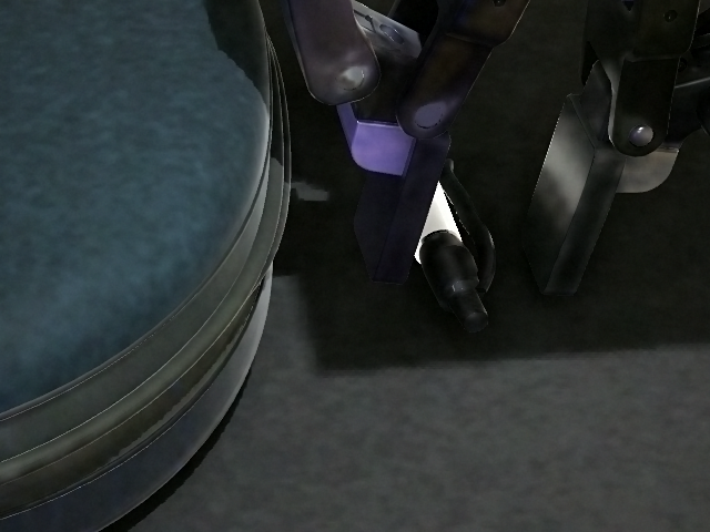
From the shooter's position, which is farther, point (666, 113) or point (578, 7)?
point (578, 7)

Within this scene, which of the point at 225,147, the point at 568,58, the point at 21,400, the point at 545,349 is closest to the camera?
the point at 21,400

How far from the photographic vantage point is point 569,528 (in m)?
0.485

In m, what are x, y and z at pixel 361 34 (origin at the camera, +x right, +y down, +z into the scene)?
(0.001, -0.044, 0.480)

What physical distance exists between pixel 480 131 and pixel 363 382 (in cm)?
9.1

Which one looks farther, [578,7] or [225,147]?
[578,7]

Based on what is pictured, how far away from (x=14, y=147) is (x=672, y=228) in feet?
0.507

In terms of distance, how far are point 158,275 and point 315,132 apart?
13.9cm

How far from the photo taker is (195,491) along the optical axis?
1.633 feet

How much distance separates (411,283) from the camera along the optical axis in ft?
1.788

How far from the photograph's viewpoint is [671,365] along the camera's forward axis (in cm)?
52.0

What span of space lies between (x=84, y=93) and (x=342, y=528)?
98mm

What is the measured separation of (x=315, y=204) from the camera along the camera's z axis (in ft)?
1.865

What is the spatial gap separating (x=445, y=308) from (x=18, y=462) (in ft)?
0.376

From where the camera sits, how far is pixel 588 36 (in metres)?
0.518

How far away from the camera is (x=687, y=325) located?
0.530 m

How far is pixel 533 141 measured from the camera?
583 mm

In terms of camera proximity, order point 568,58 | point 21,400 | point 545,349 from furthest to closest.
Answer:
point 568,58 > point 545,349 > point 21,400

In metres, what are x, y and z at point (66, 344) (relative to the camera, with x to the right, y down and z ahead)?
(-0.051, 0.014, 0.446)

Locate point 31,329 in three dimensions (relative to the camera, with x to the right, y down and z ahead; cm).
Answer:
(-5.6, 1.1, 44.4)

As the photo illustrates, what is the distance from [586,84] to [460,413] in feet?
0.239

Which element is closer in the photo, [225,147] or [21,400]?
[21,400]

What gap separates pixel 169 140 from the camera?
1.570 feet
